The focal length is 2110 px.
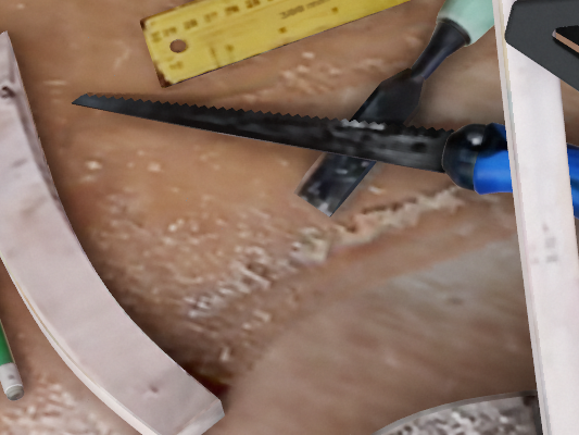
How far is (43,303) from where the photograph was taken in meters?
0.88

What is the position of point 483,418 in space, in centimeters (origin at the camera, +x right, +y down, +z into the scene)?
(7.3, 7.6, 79.6)

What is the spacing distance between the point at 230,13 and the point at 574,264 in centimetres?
28.0

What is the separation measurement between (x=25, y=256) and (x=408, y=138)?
0.17m

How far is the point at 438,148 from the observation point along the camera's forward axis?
0.90 meters

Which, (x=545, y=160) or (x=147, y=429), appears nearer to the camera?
(x=545, y=160)

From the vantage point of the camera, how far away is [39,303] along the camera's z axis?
882 millimetres

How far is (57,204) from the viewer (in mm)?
904

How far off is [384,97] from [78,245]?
0.15 meters

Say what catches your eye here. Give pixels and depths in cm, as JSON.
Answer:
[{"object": "blue handled hand saw", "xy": [456, 154], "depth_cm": 88.8}]

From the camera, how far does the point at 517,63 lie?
0.72 m

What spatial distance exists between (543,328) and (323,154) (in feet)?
0.66

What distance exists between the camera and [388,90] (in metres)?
0.92

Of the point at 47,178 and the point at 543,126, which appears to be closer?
the point at 543,126

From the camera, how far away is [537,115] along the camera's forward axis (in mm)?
724

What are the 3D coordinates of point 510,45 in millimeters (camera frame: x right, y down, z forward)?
(74, -58, 710)

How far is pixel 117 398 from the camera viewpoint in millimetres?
857

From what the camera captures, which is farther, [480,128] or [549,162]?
[480,128]
